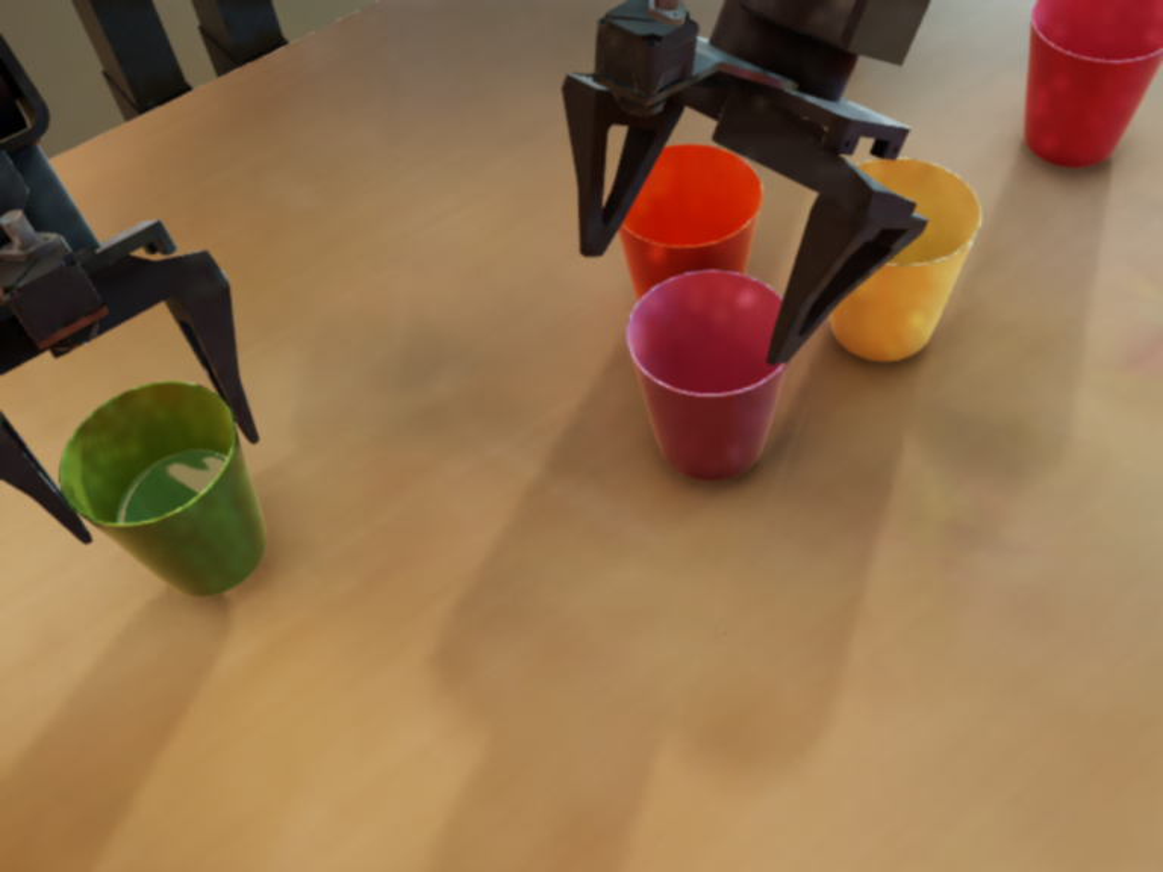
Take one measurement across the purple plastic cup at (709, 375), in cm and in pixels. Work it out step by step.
Physical size ≈ 10.1 cm
Edge pixels: (700, 271), (719, 479)
Size in pixels = √((719 - 700)² + (479 - 271)²) = 209 px
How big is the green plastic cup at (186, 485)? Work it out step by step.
Physical size ≈ 9.8 cm
Edge pixels: (93, 410), (264, 549)
Size in pixels = √((264 - 93)² + (549 - 410)²) = 220 px
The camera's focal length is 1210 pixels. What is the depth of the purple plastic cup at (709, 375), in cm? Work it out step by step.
Distance from the camera = focal length · physical size / size in pixels = 1210 · 10.1 / 209 = 58.5 cm
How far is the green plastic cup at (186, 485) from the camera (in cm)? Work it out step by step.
Distance from the camera = focal length · physical size / size in pixels = 1210 · 9.8 / 220 = 53.9 cm
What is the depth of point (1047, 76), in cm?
66.4
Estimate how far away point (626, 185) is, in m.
0.53
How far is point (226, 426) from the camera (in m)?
0.54
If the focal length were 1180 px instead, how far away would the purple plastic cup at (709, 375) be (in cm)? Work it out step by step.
Distance from the camera = focal length · physical size / size in pixels = 1180 · 10.1 / 209 = 57.0 cm
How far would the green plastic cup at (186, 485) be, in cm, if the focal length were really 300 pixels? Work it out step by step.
Distance from the camera = focal length · physical size / size in pixels = 300 · 9.8 / 220 = 13.4 cm
